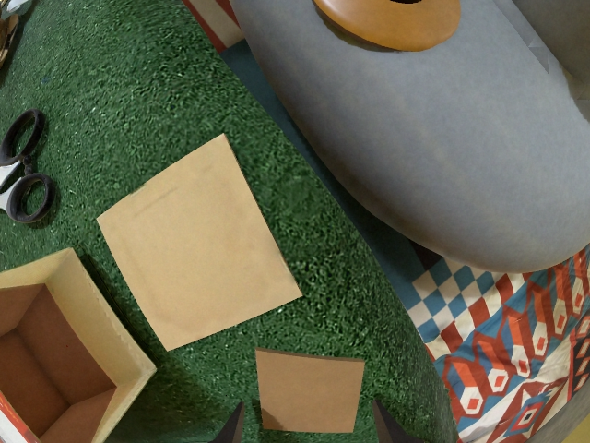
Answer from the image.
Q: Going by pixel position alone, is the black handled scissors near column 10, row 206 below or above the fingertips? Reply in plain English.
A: In the image, the black handled scissors near column 10, row 206 is above the fingertips.
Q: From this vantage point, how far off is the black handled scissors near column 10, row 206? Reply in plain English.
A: In camera coordinates, the black handled scissors near column 10, row 206 have a depth of 9.9 centimeters.
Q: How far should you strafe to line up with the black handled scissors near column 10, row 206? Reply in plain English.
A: To line the gripper up with the black handled scissors near column 10, row 206, it needs to move 17.2 centimeters to the left.
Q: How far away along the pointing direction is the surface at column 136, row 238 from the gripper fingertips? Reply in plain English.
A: The forward distance from the fingertips along the gripper's axis to the surface at column 136, row 238 is 1.2 centimeters.
